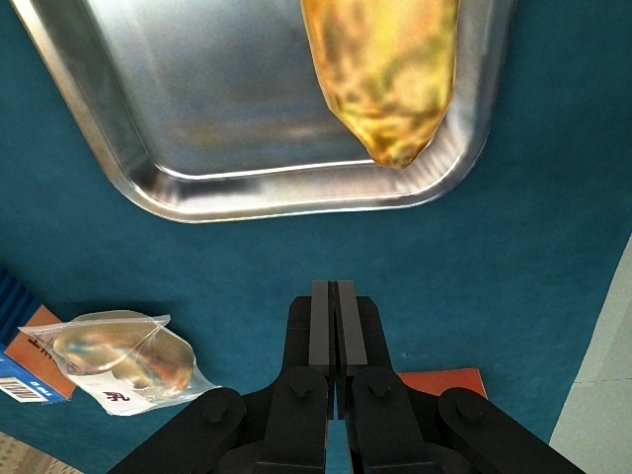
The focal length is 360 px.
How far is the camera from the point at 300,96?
17.0 cm

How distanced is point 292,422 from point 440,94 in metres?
0.108

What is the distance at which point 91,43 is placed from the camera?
0.156m

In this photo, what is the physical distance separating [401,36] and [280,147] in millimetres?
92

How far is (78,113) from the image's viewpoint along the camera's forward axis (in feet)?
0.536

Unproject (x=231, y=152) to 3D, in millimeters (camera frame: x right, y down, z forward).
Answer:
(-45, -45, 191)

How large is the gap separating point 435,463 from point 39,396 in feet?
1.188

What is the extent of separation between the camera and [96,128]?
0.168 meters

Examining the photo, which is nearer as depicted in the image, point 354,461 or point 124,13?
point 354,461

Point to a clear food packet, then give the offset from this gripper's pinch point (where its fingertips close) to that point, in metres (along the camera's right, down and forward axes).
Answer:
(137, 367), offset (-0.137, 0.071, 0.145)

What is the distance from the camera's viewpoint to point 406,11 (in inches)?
4.11

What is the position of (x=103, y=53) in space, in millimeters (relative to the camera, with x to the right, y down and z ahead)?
(-96, -82, 160)

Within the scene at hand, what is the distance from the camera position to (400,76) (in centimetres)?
11.7

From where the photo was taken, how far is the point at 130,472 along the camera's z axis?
65 mm

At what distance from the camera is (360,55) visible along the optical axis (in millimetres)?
113

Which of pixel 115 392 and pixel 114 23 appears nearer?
pixel 114 23

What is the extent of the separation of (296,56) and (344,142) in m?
0.047

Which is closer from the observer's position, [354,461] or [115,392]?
[354,461]
